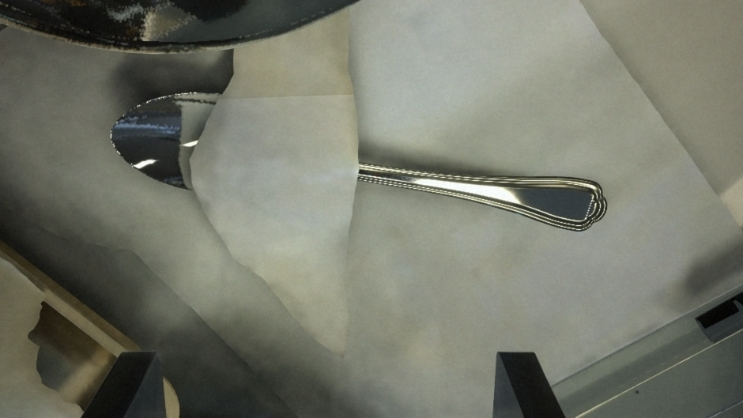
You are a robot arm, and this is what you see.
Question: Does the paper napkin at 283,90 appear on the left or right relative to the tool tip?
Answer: left

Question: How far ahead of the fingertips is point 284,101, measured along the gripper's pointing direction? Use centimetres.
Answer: 9.6 centimetres

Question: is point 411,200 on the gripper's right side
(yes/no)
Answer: yes

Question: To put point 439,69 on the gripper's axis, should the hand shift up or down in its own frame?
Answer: up

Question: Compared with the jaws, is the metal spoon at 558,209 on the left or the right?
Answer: right

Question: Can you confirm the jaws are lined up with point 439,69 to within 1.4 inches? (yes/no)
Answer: no

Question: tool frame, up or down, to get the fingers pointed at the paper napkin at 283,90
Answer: up

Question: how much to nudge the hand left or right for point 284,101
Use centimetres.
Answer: 1.8 centimetres left

